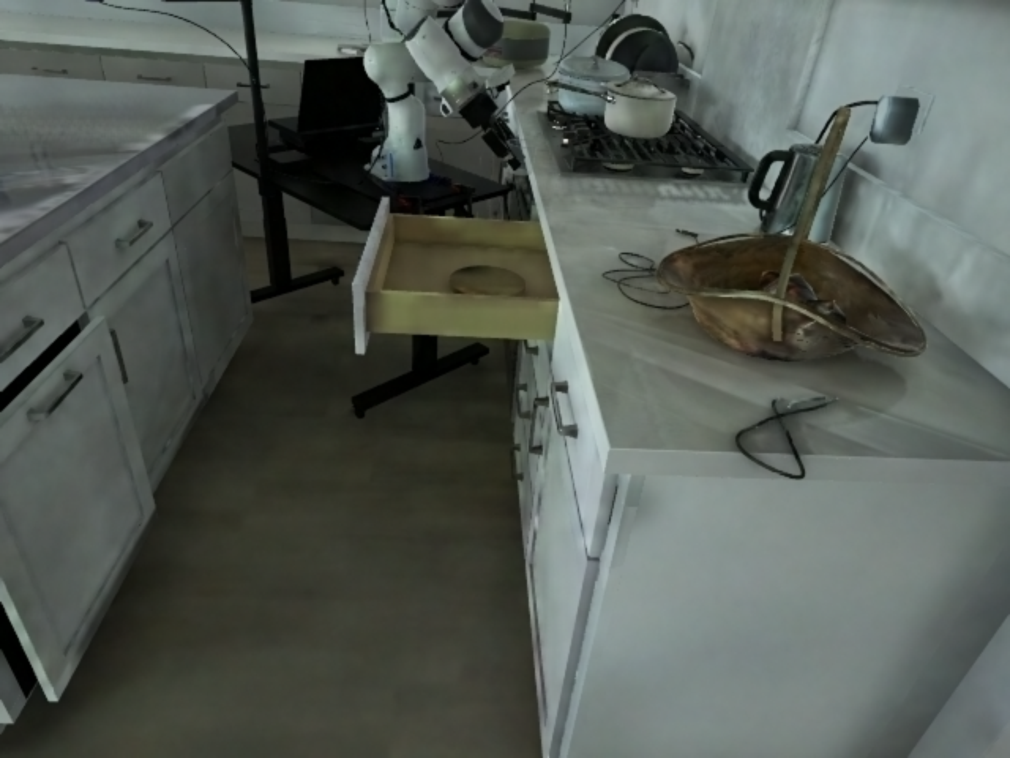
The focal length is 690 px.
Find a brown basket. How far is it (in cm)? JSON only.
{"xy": [756, 333], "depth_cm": 100.7}
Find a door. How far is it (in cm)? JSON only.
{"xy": [564, 608], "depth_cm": 120.0}
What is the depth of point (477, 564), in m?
1.88
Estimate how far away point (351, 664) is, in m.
1.59
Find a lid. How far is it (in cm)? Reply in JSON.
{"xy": [608, 70], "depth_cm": 225.4}
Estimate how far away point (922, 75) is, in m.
1.27
